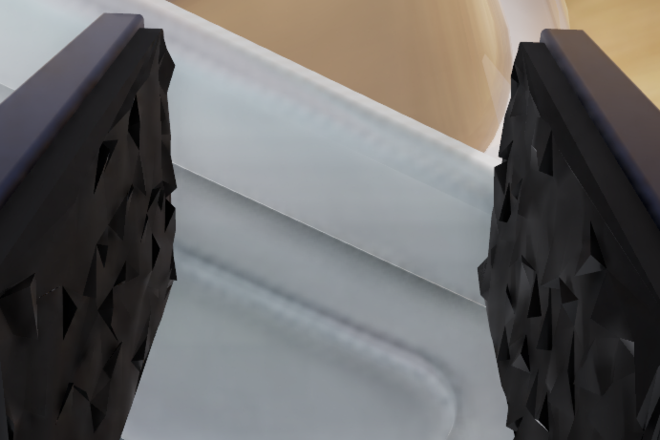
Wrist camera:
From the fingertips, the distance to the surface at (222, 127) comes to 5.5 cm.
